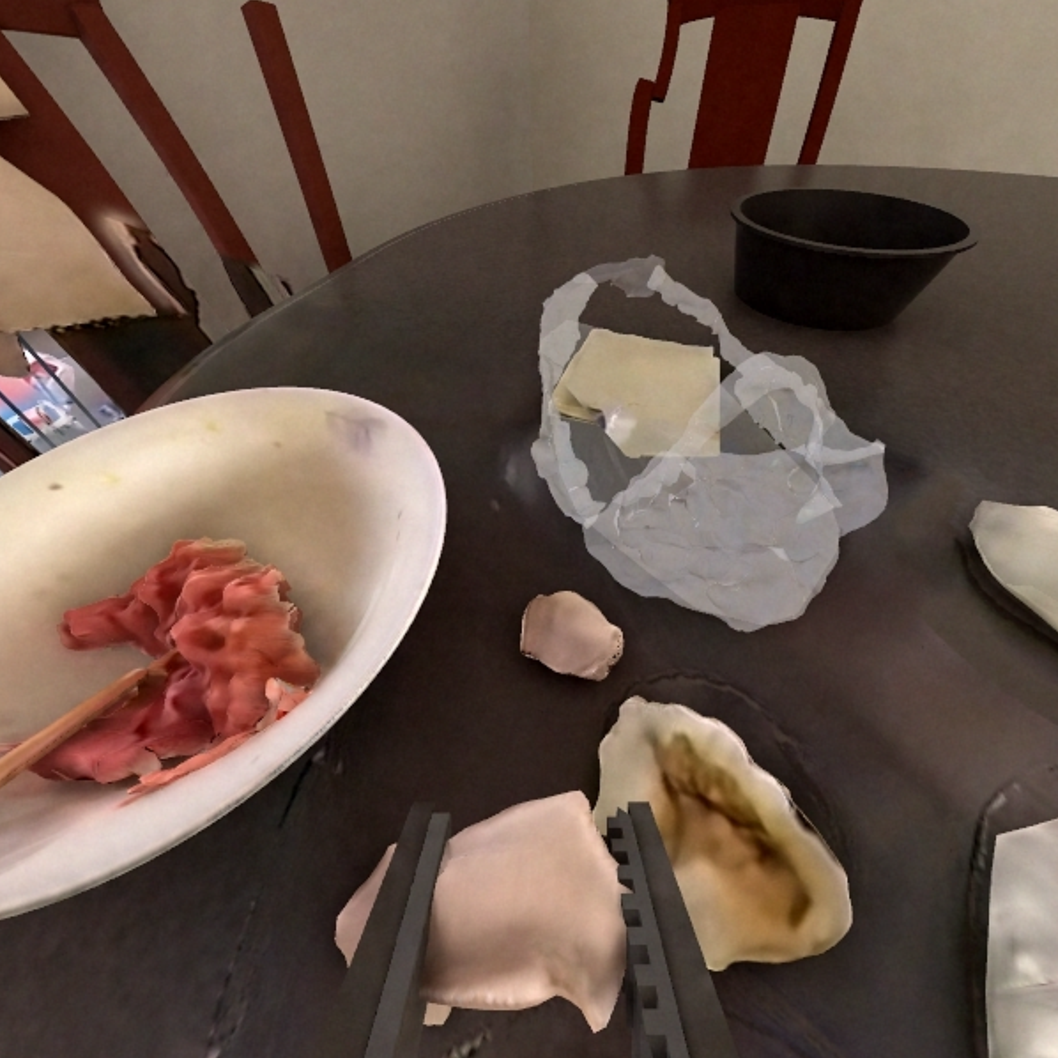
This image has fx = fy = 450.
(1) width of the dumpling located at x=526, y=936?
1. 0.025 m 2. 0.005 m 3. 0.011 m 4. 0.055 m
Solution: 1.
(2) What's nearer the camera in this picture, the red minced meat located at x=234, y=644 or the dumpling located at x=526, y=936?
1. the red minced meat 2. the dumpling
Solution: 2.
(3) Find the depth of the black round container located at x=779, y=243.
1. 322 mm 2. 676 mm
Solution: 1.
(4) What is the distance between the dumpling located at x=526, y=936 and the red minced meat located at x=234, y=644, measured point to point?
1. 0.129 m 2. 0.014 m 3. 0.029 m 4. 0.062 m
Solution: 1.
